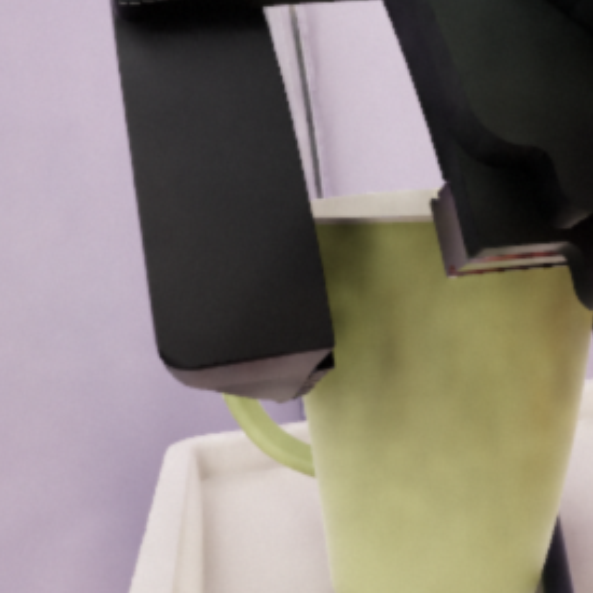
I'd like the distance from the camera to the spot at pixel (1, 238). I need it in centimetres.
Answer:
25.6
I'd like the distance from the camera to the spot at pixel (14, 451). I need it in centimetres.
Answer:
26.2
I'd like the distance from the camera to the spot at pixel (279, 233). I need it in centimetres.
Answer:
7.5
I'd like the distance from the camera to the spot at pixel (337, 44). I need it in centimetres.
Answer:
39.5
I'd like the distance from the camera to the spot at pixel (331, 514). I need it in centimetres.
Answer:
15.6
